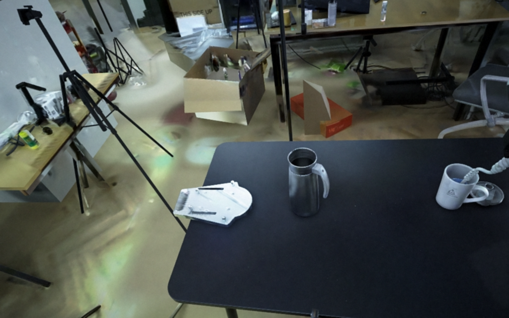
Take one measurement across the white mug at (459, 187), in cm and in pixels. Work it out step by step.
True size ≈ 12.8 cm
Opposite edges: (451, 163), (464, 203)
Size in the image = √((464 − 451)² + (203 − 163)²) = 42 px
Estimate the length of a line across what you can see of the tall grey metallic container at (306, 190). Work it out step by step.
True size ≈ 12.2 cm
Opposite edges: (288, 183), (328, 181)
Size in the image = √((328 − 288)² + (183 − 181)²) = 40 px
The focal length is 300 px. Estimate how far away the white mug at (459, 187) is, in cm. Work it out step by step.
Depth = focal length × true size ÷ size in the image = 300 × 12.8 ÷ 42 = 91.4 cm
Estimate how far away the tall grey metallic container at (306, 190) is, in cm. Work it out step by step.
Depth = focal length × true size ÷ size in the image = 300 × 12.2 ÷ 40 = 91.5 cm
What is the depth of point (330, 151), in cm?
118.5
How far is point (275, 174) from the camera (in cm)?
113.8
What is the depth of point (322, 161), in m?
1.15
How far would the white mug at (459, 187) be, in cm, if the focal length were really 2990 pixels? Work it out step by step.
Depth = focal length × true size ÷ size in the image = 2990 × 12.8 ÷ 42 = 911.2 cm
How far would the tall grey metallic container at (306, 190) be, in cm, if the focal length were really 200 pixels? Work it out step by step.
Depth = focal length × true size ÷ size in the image = 200 × 12.2 ÷ 40 = 61.0 cm
